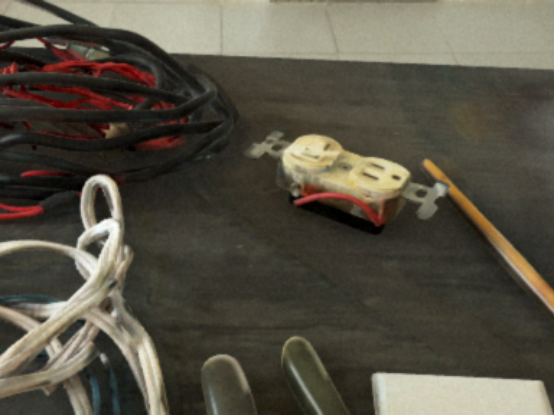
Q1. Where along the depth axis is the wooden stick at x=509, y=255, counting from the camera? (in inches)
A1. 14.0 inches

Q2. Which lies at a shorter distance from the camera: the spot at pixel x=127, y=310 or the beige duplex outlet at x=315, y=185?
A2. the spot at pixel x=127, y=310

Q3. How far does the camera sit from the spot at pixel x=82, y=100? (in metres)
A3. 0.438 metres

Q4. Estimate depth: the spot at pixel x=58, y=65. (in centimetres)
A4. 42.7 centimetres

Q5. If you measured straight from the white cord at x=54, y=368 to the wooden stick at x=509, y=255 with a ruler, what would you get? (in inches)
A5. 9.1 inches

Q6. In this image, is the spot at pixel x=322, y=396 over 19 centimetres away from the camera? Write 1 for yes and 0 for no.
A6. 1

